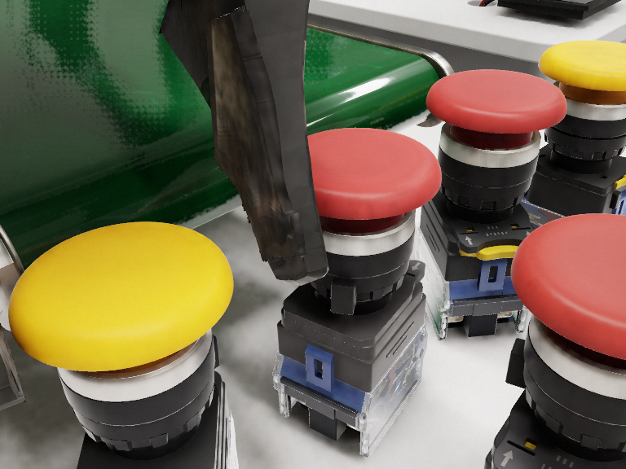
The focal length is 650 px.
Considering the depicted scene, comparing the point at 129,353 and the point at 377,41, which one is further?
the point at 377,41

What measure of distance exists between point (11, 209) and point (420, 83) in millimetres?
130

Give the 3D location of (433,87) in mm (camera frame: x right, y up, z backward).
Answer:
(33, 41, -181)

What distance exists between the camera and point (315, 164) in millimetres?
140

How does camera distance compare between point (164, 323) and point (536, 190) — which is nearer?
point (164, 323)

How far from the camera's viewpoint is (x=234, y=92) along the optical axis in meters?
0.12

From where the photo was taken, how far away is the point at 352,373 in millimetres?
155

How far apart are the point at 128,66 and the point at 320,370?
0.13m

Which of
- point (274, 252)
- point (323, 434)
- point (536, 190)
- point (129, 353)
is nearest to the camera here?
point (129, 353)

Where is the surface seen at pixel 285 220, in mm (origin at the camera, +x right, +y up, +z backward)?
(-5, 2, -111)

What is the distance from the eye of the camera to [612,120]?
20.1cm

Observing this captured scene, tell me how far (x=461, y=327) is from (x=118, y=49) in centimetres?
15.7

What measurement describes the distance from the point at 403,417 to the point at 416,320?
0.096 ft

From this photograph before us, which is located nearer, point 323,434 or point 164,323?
point 164,323

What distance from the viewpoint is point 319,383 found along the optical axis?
16.1cm

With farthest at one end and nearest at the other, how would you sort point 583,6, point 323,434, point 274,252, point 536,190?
point 583,6
point 536,190
point 323,434
point 274,252

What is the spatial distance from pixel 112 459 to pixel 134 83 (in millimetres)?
124

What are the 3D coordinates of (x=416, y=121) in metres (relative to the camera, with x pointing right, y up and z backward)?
(0.035, 0.038, -0.218)

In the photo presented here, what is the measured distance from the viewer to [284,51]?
11.3 centimetres

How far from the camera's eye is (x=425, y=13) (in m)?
0.55

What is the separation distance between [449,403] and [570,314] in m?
0.09

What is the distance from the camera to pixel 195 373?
0.11m

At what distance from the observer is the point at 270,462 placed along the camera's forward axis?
167mm
